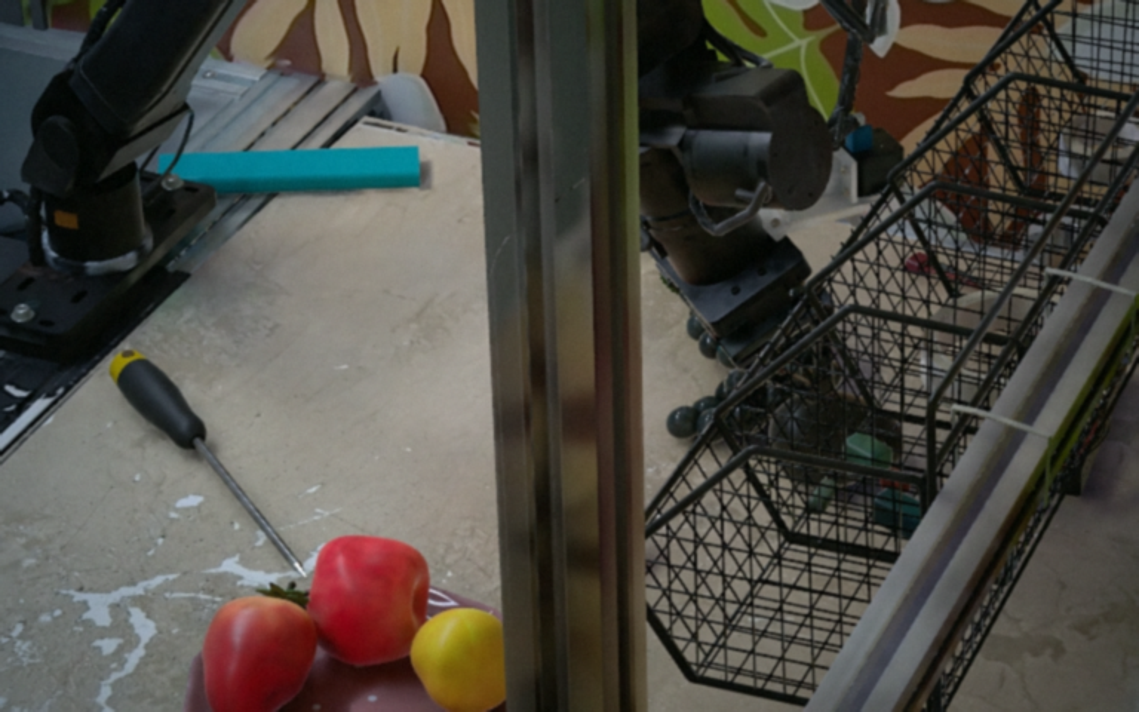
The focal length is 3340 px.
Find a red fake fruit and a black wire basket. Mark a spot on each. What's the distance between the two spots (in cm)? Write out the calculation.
Red fake fruit: pixel (377, 591), depth: about 179.1 cm
Black wire basket: pixel (1049, 227), depth: about 138.0 cm
Gap in the image plane: about 35.0 cm
Depth gap = 179.1 - 138.0 = 41.1 cm
Straight-line distance = sqrt(gap in the image plane^2 + depth gap^2) = sqrt(35.0^2 + 41.1^2) = 54.0 cm
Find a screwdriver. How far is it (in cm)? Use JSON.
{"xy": [172, 414], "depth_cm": 202.6}
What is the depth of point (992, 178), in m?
2.237
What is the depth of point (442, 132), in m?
2.404
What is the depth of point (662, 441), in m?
2.027
